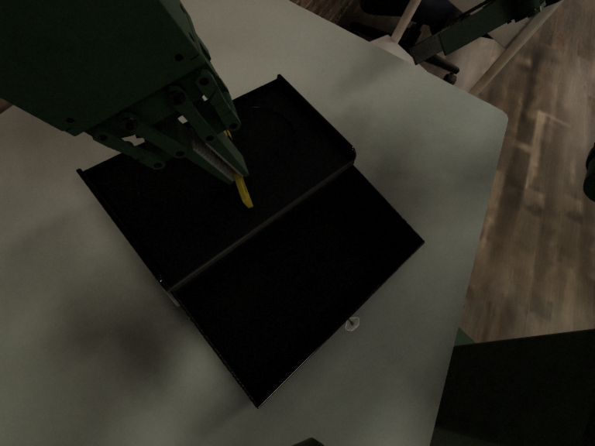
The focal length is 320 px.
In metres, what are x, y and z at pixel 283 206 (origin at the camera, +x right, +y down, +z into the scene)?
(-0.014, -0.017, 0.330)

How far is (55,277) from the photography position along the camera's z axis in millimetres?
327

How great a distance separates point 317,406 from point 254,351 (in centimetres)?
8.3

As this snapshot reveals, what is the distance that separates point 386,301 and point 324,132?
0.213 meters

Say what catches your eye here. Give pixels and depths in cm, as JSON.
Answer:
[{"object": "yellow utility knife", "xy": [238, 182], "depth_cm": 30.8}]

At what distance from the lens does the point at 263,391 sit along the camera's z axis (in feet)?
0.968

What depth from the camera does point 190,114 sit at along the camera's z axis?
0.691ft

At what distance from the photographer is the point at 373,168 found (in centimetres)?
46.4

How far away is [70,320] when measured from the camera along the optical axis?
314mm

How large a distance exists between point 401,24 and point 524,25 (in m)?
0.378

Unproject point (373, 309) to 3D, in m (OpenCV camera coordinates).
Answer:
(0.088, 0.101, 0.376)

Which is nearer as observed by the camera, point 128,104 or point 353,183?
point 128,104

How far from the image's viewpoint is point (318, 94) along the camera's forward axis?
505 millimetres

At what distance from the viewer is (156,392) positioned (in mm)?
302

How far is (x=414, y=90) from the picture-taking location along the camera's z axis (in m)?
0.552

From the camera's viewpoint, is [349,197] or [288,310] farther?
[349,197]

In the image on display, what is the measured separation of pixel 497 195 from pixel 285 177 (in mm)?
1509

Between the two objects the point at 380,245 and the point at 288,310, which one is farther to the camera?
the point at 380,245
